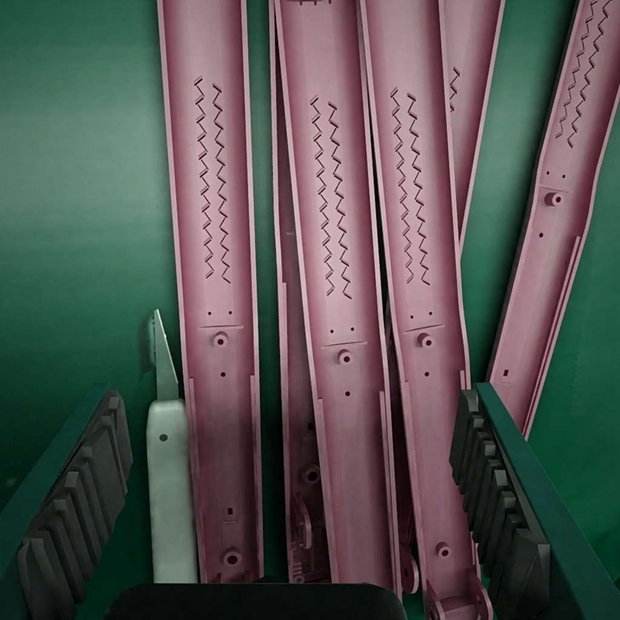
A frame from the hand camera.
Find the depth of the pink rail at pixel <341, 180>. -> The photo places the pink rail at pixel <341, 180> at a depth of 189 mm.
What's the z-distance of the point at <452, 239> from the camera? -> The range from the camera to the point at <452, 239> is 196 mm.
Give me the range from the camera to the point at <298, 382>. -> The distance from the camera to the point at <298, 382> is 212 mm.
